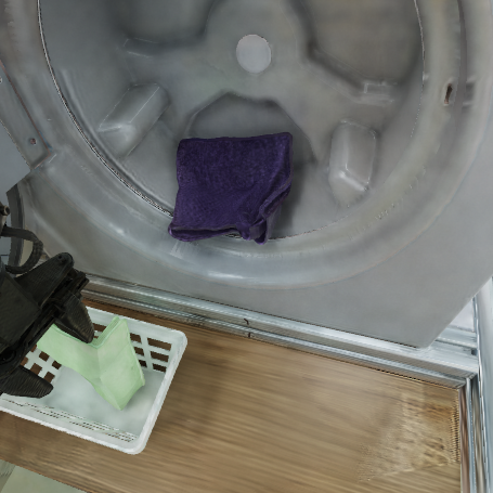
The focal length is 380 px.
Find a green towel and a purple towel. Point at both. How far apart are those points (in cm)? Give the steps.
Green towel: pixel (106, 366), depth ≈ 29.5 cm
Purple towel: pixel (254, 180), depth ≈ 33.1 cm
Gap in the image plane ≈ 19.6 cm
Depth gap = 33.1 - 29.5 = 3.6 cm
Total distance = √(gap in the image plane² + depth gap²) = √(19.6² + 3.6²) = 19.9 cm
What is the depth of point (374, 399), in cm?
34.1
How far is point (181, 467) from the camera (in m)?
0.32
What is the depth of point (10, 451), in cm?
33.2
